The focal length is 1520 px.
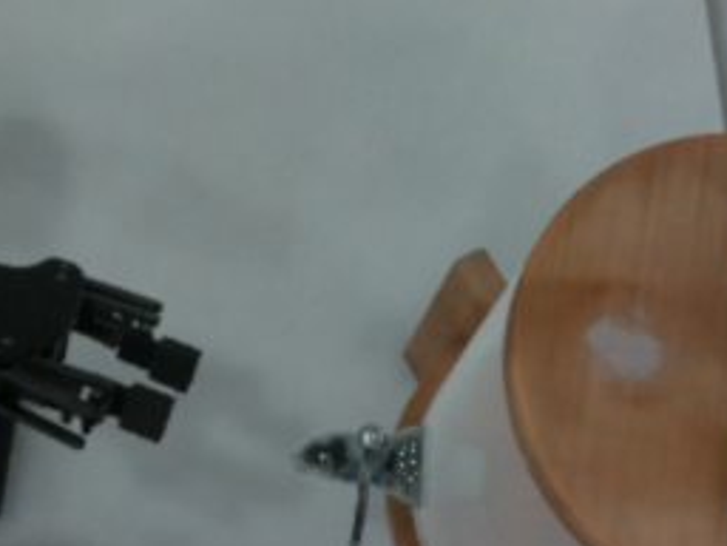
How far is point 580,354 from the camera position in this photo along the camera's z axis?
459 millimetres

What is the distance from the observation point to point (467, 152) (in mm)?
828

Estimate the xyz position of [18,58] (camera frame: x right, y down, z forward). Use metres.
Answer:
(-0.189, -0.118, 0.816)

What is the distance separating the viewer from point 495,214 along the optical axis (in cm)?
81.8

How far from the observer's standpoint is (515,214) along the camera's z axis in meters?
0.819

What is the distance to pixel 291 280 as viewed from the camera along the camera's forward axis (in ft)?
2.603

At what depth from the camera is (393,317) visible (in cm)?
79.3

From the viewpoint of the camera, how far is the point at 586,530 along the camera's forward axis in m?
0.444

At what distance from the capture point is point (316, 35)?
840 mm

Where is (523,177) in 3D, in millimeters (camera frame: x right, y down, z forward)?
(85, -51, 827)

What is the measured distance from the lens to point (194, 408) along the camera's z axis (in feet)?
2.512

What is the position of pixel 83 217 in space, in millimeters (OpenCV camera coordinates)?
(-147, -29, 791)
